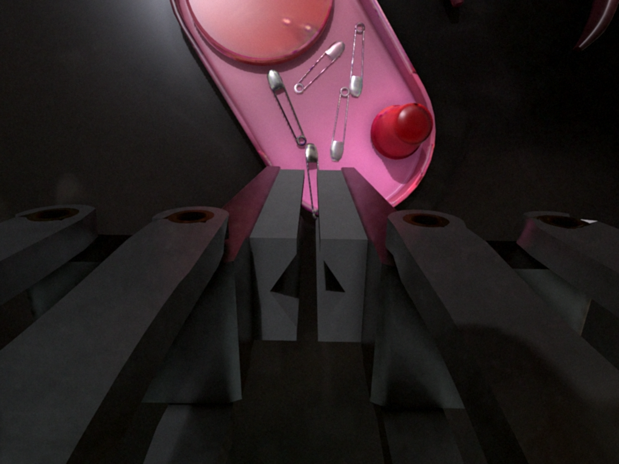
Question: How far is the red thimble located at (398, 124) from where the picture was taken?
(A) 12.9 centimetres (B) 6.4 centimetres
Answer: (A) 12.9 centimetres

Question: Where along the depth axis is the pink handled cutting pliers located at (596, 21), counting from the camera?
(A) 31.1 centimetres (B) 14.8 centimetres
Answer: (B) 14.8 centimetres

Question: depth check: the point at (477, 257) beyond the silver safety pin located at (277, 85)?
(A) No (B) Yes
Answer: (A) No

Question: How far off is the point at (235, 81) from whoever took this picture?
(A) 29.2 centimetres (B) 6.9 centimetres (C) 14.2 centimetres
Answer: (C) 14.2 centimetres

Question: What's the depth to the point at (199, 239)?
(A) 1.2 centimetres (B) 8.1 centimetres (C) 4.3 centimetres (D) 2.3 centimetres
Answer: (C) 4.3 centimetres

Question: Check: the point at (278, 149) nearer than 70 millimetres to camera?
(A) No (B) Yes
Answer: (A) No

